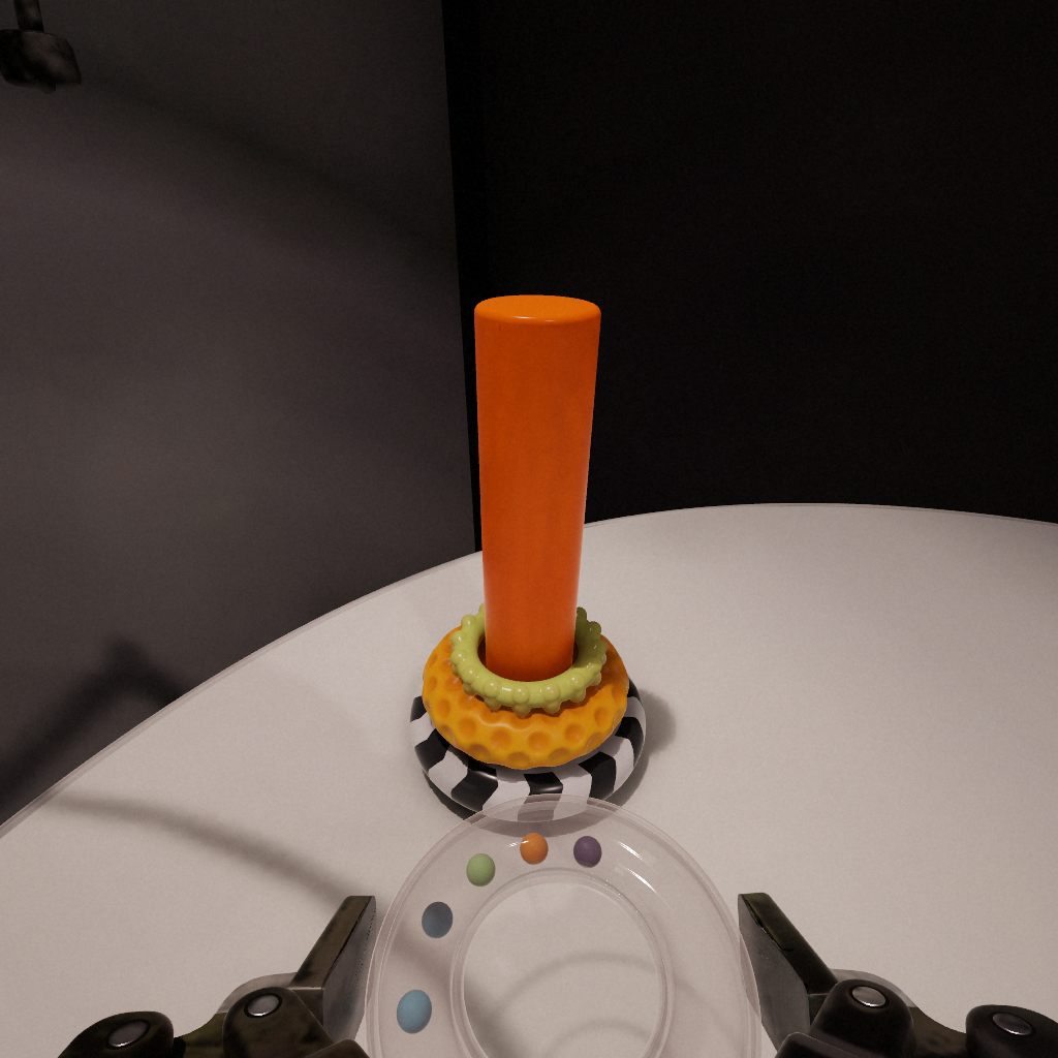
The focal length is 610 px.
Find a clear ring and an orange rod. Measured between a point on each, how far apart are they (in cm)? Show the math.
Clear ring: at (624, 857), depth ≈ 14.7 cm
Orange rod: at (515, 377), depth ≈ 18.6 cm
Difference in the image plane ≈ 12.8 cm
Depth difference = 18.6 - 14.7 = 3.9 cm
Total distance = √(difference in the image plane² + depth difference²) = √(12.8² + 3.9²) = 13.4 cm
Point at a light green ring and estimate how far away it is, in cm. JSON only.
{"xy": [528, 697], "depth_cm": 23.2}
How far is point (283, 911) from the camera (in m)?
0.218
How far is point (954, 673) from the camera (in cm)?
31.9
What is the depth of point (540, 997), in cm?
19.3
